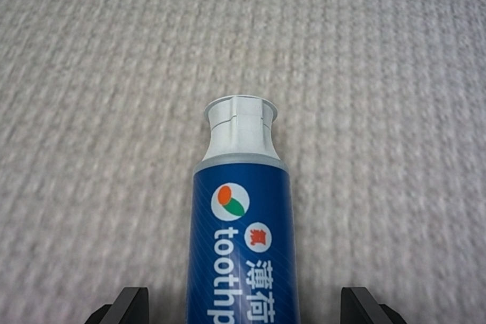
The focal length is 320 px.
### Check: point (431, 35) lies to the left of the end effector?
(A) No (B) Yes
(A) No

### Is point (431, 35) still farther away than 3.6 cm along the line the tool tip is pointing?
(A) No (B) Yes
(B) Yes

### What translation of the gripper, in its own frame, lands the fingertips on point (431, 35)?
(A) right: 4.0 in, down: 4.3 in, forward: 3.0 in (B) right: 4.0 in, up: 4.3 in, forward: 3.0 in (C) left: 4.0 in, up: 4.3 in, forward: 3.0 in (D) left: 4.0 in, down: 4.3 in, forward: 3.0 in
(B) right: 4.0 in, up: 4.3 in, forward: 3.0 in

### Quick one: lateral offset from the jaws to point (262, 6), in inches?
Right: 0.5 in

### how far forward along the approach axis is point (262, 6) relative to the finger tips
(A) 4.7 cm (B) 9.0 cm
(B) 9.0 cm

